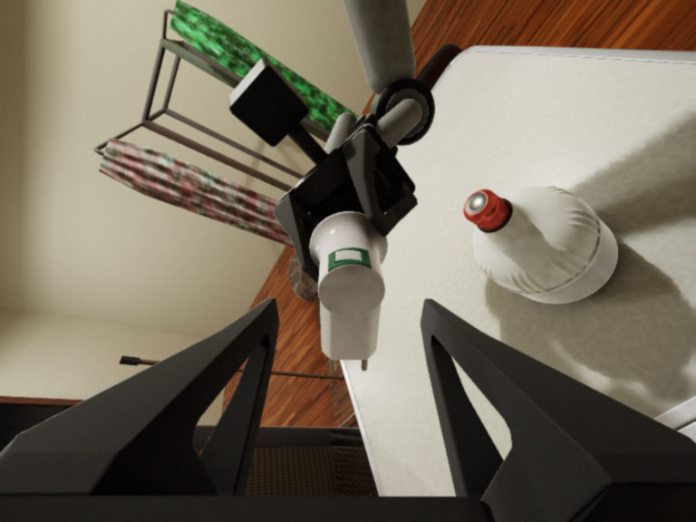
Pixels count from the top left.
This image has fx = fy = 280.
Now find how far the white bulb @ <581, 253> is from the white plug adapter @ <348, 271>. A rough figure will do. Around 0.20 m.
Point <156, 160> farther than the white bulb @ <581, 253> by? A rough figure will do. Around 0.90 m.
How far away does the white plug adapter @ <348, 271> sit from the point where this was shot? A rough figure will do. Around 0.13 m.
